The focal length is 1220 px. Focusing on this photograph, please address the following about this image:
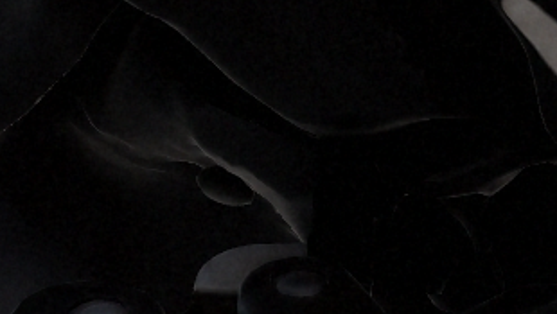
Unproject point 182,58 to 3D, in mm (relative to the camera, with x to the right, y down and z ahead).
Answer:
(-14, -14, 175)

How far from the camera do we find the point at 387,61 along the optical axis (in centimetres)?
15.0

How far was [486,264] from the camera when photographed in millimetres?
157

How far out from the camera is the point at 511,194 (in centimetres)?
17.2

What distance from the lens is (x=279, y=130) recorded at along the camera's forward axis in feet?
0.54

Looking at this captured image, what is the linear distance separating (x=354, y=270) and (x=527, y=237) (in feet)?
0.17

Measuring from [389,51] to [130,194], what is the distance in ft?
0.25

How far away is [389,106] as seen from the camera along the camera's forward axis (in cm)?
15.3

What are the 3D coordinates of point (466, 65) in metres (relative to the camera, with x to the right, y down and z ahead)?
(0.024, -0.012, 0.154)

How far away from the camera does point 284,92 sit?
159 millimetres

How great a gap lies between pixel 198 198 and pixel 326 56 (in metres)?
0.06

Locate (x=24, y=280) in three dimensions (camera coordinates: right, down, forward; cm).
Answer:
(-4.4, 2.2, 22.2)

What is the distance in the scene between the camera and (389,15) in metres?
0.15

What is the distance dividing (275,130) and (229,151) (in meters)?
0.01

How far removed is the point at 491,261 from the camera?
0.530ft

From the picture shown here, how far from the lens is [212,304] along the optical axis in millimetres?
128
